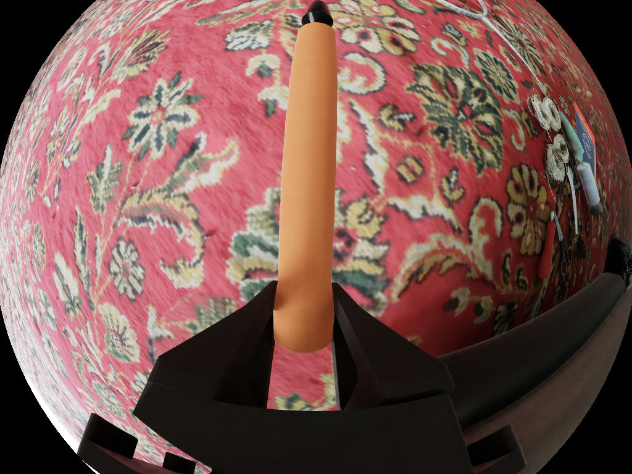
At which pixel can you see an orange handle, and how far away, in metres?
(309,198), 0.085 metres

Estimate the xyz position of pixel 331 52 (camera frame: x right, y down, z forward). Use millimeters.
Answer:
(8, -91, 83)

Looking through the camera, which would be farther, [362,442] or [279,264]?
[279,264]

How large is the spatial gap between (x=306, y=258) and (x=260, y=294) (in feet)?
0.081

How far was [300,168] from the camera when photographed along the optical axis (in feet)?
0.278

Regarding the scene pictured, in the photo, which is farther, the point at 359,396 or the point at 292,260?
the point at 292,260

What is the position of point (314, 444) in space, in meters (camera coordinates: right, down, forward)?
(0.000, 0.038, 0.028)

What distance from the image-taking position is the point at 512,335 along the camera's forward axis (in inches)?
4.81

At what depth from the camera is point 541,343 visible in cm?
9.6

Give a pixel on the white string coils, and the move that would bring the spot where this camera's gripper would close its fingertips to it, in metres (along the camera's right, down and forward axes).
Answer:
[553, 171], offset (0.350, -0.122, 0.063)

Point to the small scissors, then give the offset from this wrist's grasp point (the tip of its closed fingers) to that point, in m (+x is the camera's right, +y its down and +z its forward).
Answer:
(563,250), offset (0.388, -0.007, 0.073)

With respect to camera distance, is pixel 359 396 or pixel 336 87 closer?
pixel 359 396

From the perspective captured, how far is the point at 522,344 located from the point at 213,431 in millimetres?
203

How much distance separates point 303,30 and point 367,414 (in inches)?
5.95

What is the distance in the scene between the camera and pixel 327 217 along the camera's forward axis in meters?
0.089

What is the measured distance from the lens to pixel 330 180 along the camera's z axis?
0.089 meters

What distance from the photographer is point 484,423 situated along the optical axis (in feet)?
0.228

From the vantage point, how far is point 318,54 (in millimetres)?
80

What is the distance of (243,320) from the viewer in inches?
2.57

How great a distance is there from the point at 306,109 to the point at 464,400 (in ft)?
0.573
